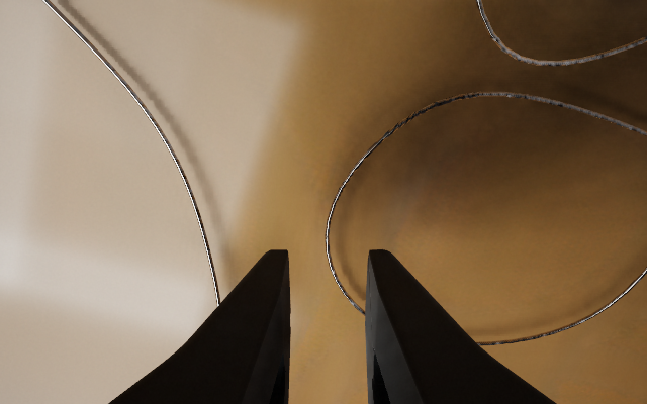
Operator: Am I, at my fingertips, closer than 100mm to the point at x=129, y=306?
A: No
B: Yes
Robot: B
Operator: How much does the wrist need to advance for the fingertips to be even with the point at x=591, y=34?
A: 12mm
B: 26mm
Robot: A
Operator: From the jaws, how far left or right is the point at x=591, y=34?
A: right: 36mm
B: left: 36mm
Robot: A
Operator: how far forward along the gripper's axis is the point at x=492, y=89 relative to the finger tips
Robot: 12mm
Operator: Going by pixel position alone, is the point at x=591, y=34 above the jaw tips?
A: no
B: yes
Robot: B
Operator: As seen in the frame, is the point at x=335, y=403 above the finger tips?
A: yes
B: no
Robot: B
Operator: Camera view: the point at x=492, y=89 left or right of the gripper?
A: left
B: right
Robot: B
